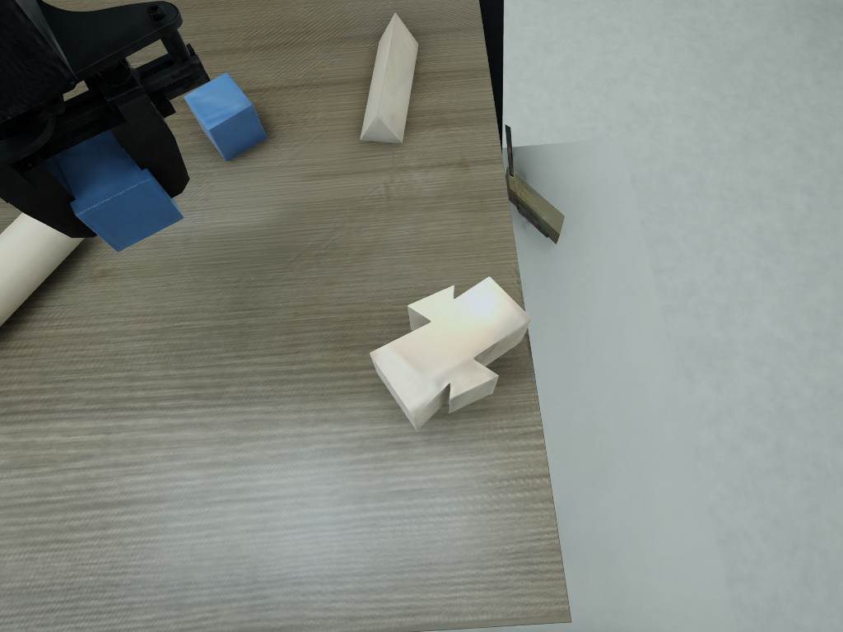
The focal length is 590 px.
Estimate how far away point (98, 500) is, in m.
0.292
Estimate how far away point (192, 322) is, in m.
0.324
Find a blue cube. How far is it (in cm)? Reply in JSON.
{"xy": [227, 111], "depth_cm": 33.6}
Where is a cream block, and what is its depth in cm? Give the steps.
Location: (486, 310)
Opposite edges: (383, 382), (526, 311)
Size in pixels = √((526 − 383)² + (382 − 311)²) = 160 px
Real size ≈ 6.4 cm
Distance from the camera = focal length × real size ÷ size in pixels = 590 × 6.4 ÷ 160 = 23.6 cm
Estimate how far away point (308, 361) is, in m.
0.313
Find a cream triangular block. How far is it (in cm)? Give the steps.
Location: (390, 110)
Opposite edges: (373, 75), (412, 82)
Size in pixels = √((412 − 373)² + (82 − 75)²) = 40 px
Real size ≈ 2.5 cm
Distance from the camera = focal length × real size ÷ size in pixels = 590 × 2.5 ÷ 40 = 36.9 cm
